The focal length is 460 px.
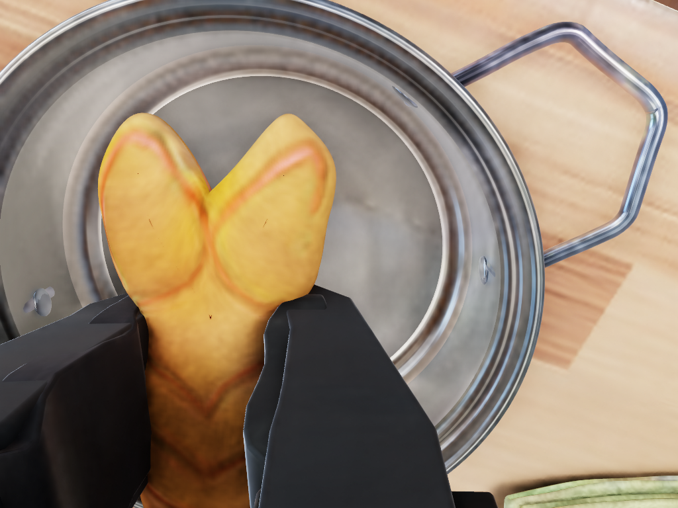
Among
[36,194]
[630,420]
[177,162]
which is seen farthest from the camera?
[630,420]

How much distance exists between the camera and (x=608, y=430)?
12.5 centimetres

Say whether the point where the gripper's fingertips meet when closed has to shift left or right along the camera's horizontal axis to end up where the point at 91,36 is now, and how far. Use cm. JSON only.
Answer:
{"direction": "left", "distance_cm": 1.8}

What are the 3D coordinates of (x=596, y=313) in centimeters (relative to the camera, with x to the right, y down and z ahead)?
(6.4, 1.5, 11.4)

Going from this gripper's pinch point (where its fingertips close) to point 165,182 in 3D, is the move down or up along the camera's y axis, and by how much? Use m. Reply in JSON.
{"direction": "up", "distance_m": 0.026}

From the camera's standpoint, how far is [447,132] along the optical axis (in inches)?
2.92

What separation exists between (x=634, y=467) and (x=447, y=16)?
0.129 m

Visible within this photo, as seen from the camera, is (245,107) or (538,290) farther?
(245,107)

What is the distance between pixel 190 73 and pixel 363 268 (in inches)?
2.20

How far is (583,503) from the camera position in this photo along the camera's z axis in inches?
4.87

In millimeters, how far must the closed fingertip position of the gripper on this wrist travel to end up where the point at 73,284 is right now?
53

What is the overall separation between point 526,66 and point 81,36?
8.2 centimetres

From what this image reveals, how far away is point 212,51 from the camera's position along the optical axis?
8.9 centimetres

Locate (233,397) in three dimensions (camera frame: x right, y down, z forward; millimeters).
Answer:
(-15, 20, 63)

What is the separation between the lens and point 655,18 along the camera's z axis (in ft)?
0.302

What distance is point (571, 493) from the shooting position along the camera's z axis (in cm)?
12.5

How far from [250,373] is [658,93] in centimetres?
7.4

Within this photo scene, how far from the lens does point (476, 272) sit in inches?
3.86

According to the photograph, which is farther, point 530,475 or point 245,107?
point 530,475

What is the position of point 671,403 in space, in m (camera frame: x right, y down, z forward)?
(0.088, 0.040, 0.122)

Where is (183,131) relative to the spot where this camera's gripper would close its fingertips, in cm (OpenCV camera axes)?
(-1.5, -4.2, 2.4)

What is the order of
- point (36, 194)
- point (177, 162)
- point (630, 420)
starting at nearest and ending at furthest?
point (177, 162) < point (36, 194) < point (630, 420)

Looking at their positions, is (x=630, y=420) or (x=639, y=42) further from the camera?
(x=630, y=420)

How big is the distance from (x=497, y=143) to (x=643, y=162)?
0.026m

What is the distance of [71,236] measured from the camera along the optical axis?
0.103 metres

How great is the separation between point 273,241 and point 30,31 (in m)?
0.078

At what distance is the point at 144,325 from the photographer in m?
0.065
